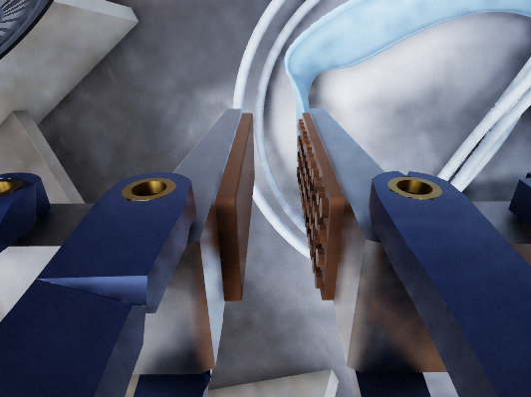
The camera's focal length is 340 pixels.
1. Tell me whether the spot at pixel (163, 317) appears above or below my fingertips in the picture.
In the picture, the spot at pixel (163, 317) is below the fingertips.
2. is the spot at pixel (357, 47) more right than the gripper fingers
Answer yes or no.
yes
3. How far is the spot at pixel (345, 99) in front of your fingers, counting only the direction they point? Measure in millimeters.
About 119 mm, forward only.
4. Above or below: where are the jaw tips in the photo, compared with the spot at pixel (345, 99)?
The jaw tips appear below the spot at pixel (345, 99) in the photo.
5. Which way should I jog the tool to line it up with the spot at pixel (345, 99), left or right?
Right.
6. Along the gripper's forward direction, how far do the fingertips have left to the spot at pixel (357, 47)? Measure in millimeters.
Approx. 98 mm.
